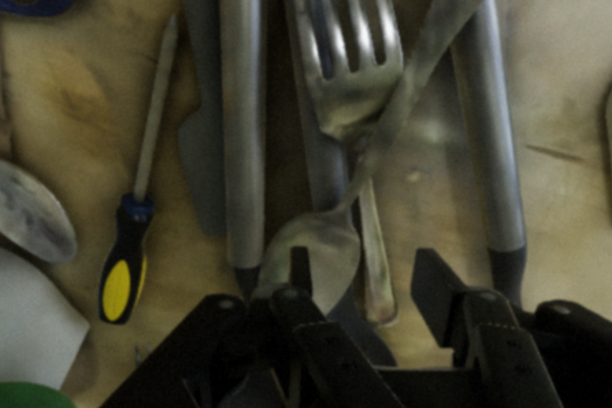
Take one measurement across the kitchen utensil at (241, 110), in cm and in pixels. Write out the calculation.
Real size ≈ 1.9 cm
Edge pixels: (223, 110), (265, 110)
Apparent size = 265 - 223 = 42 px
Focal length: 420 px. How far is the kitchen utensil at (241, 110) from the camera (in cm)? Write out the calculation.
Depth = focal length * real size / apparent size = 420 * 1.9 / 42 = 19.0 cm
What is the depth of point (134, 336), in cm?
32.5
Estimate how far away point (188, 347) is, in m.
0.10
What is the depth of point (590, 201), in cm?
23.6
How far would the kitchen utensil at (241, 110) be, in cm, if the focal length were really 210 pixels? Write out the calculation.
Depth = focal length * real size / apparent size = 210 * 1.9 / 42 = 9.5 cm
